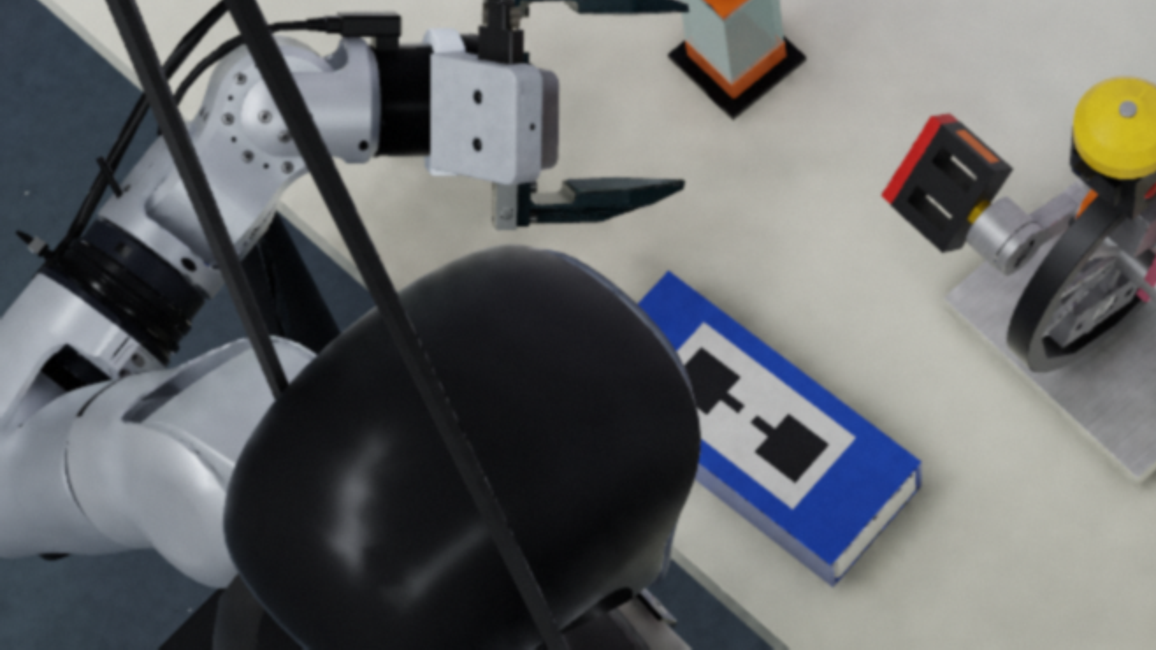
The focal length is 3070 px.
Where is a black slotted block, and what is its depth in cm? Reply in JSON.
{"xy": [970, 194], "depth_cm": 133.3}
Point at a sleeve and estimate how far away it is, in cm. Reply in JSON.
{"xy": [768, 462], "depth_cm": 137.2}
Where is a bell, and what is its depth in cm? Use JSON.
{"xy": [1144, 141], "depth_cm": 121.0}
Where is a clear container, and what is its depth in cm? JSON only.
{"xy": [729, 57], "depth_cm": 144.5}
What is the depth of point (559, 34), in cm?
150.9
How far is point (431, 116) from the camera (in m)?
1.30
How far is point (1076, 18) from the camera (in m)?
1.49
